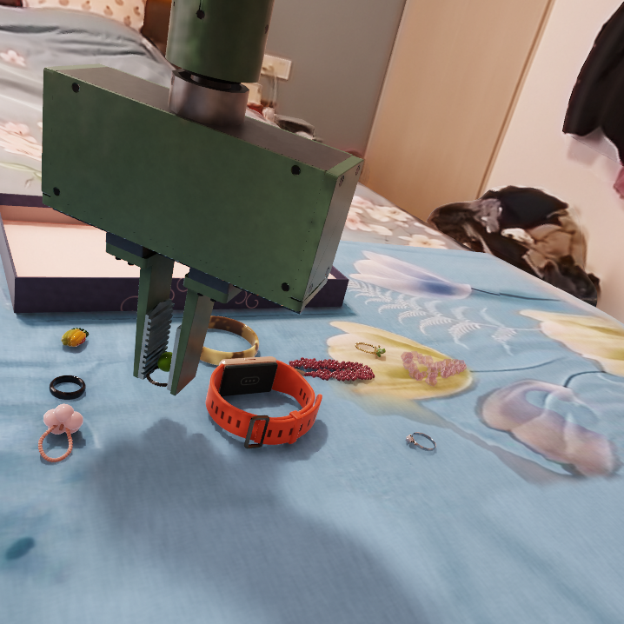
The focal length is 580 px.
depth of the black ring at column 66, row 379 (centimetres) ... 38.4
closer to camera (the pink bead ring at column 72, row 423 vs the dark red beaded bracelet at column 362, row 374) ... pink bead ring
the orange smartwatch at column 263, row 429 distance to camera (centimetres) ... 36.7
